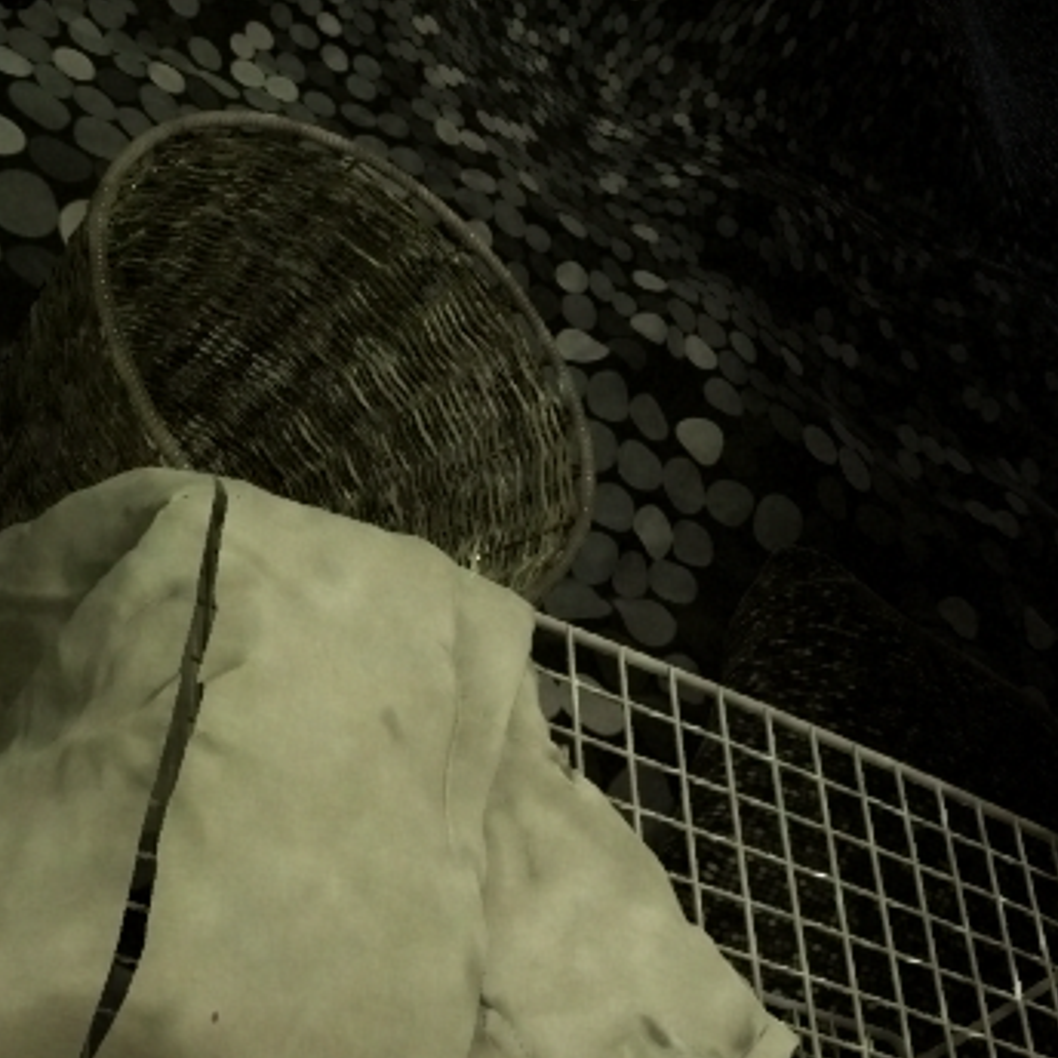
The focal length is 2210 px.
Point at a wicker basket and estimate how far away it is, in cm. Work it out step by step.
Location: (4, 459)
Edge pixels: (9, 352), (565, 360)
Apparent size = sqrt((565 - 9)^2 + (360 - 352)^2) = 556 px
Real size ≈ 27.5 cm
Depth = focal length * real size / apparent size = 2210 * 27.5 / 556 = 109.3 cm
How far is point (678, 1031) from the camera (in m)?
0.80
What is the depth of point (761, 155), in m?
1.94
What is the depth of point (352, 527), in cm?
85.3
